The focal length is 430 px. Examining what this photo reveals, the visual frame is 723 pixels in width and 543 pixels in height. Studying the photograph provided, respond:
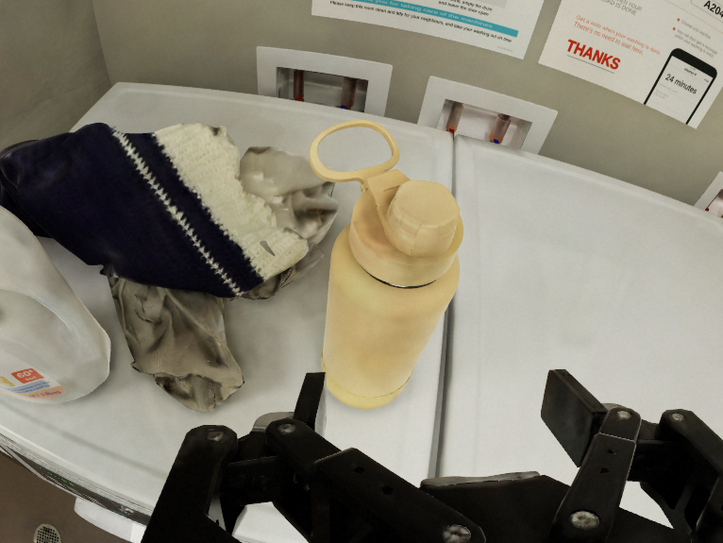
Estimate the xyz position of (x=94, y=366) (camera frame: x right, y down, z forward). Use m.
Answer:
(-0.268, 0.097, 0.371)

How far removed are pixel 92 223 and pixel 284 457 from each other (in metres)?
0.42

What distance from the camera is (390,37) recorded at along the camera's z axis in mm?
718

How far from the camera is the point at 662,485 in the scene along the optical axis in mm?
102

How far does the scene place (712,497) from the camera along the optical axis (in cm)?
6.7

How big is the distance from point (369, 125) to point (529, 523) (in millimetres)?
278

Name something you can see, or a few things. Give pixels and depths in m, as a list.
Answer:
- dark blue knitted cloth (136, 228): 0.394 m
- white detergent bottle (12, 302): 0.272 m

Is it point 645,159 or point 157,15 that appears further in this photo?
point 645,159

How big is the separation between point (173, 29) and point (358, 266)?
79.2cm

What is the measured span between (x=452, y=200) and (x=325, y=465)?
0.18 meters

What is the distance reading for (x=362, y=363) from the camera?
1.092 feet

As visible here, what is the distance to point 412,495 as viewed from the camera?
7.8 cm

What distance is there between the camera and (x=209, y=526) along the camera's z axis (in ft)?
0.23

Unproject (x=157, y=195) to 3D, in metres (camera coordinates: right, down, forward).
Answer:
(-0.204, -0.075, 0.394)

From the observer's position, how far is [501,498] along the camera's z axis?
84 millimetres

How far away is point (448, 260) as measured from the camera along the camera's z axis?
0.824 feet

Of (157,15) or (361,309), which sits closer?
(361,309)

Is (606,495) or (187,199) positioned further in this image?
(187,199)
